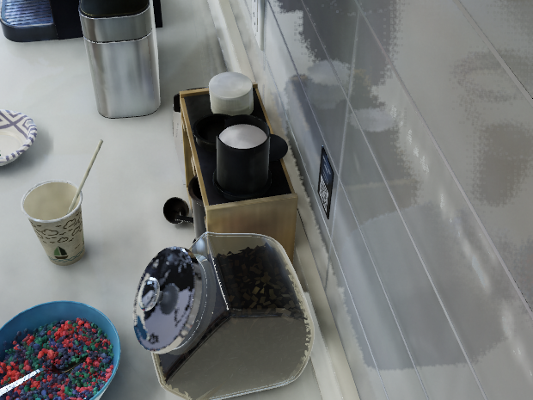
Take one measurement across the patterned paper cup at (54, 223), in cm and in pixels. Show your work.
Actual size: about 7.7 cm
Edge pixels: (36, 234), (81, 209)
Apparent size = sqrt((81 - 36)^2 + (234 - 209)^2) = 51 px
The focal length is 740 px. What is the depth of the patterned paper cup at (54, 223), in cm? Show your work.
Depth = focal length * actual size / apparent size = 740 * 7.7 / 51 = 111.7 cm
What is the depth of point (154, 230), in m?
1.169
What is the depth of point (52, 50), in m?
1.541
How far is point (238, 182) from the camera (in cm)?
91.6
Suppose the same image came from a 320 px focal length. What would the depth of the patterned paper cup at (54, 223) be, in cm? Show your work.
Depth = focal length * actual size / apparent size = 320 * 7.7 / 51 = 48.3 cm
